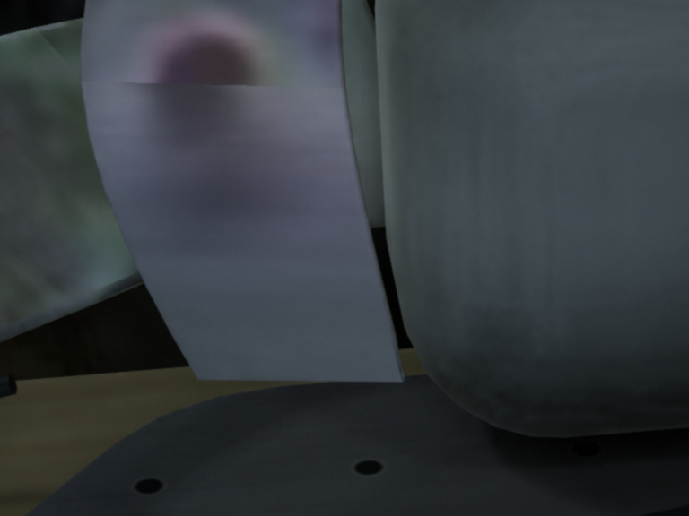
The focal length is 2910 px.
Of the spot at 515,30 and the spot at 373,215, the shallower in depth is the spot at 515,30.
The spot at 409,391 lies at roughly 54.9 centimetres from the camera.
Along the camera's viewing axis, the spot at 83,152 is 54.1 centimetres out.
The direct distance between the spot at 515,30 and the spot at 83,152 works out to 10.2 centimetres.
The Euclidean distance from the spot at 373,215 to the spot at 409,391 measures 3.4 centimetres.
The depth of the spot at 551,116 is 47.9 centimetres.
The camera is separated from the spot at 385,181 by 53.3 centimetres.
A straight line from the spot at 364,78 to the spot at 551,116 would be 8.1 centimetres long.
